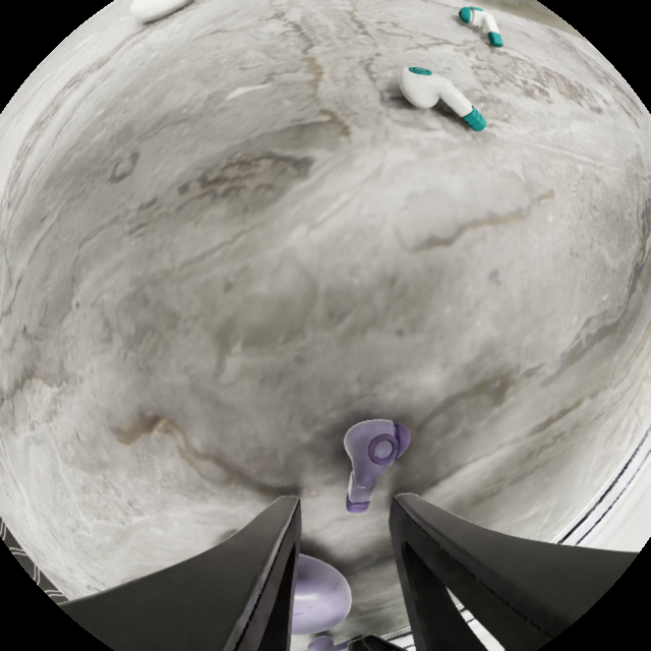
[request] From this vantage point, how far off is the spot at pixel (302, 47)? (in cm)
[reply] 6.2 centimetres
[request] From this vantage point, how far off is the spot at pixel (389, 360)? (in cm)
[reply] 6.6 centimetres
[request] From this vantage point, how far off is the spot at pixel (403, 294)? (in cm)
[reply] 6.5 centimetres
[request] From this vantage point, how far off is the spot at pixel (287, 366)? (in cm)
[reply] 6.6 centimetres
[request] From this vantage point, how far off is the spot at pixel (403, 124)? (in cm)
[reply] 6.3 centimetres
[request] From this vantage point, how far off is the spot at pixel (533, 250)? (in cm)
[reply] 6.4 centimetres
